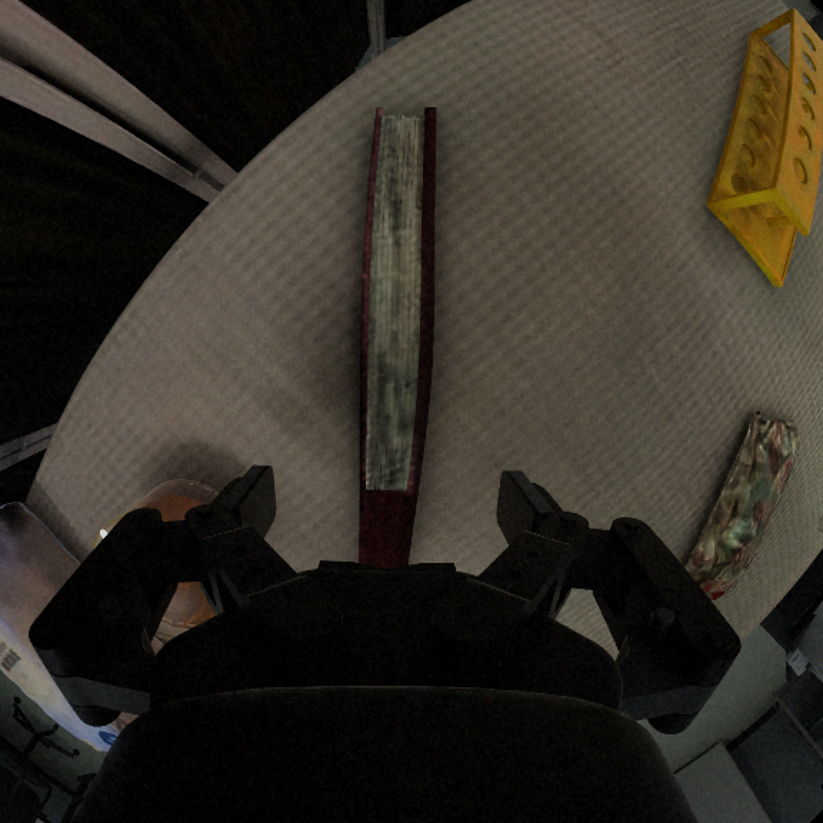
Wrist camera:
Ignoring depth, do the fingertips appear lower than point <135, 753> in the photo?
no
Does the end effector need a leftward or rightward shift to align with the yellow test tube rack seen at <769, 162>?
right
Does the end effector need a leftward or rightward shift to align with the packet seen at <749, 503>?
right
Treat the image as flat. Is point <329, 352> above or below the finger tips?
above
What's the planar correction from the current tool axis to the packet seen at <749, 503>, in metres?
right by 0.263 m and down by 0.050 m
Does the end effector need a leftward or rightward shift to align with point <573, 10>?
right
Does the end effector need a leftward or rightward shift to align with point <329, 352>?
left
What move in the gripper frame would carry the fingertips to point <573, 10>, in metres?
right by 0.120 m, up by 0.282 m and forward by 0.063 m
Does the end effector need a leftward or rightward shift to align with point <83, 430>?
left
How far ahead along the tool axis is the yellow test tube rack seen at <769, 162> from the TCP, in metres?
around 0.056 m
